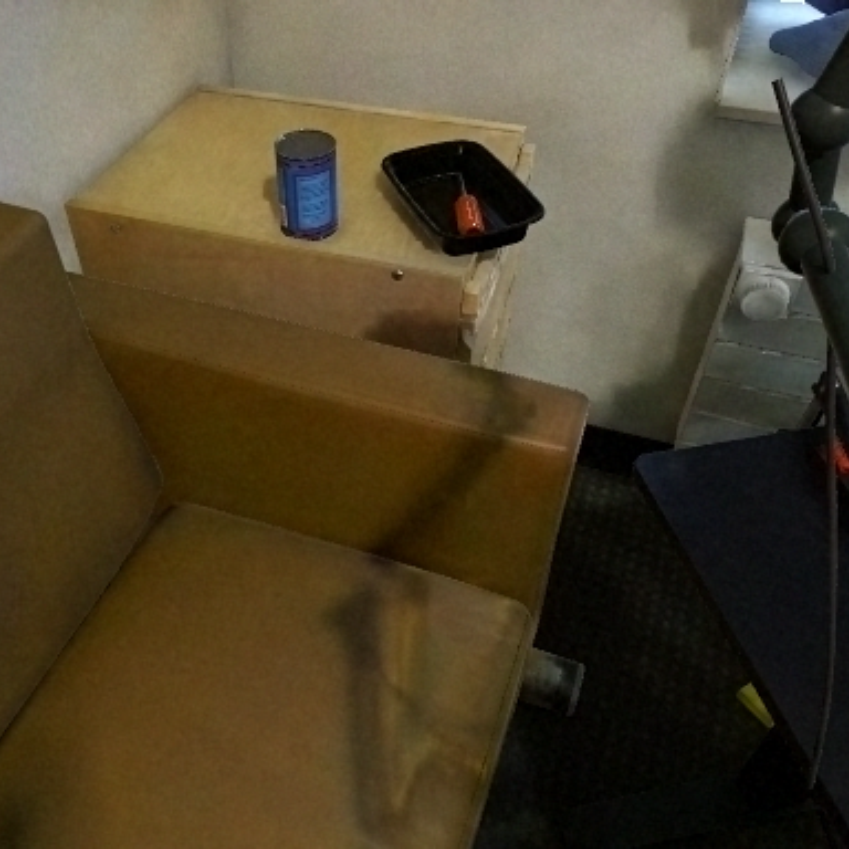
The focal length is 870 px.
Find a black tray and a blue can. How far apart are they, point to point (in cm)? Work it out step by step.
Black tray: at (511, 202), depth ≈ 110.9 cm
Blue can: at (308, 189), depth ≈ 105.3 cm
Gap across the image ≈ 25.8 cm
Depth gap = 110.9 - 105.3 = 5.6 cm
Total distance = √(gap across the image² + depth gap²) = √(25.8² + 5.6²) = 26.4 cm
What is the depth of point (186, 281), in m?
1.201
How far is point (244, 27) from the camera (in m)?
1.459
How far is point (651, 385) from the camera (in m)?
1.619
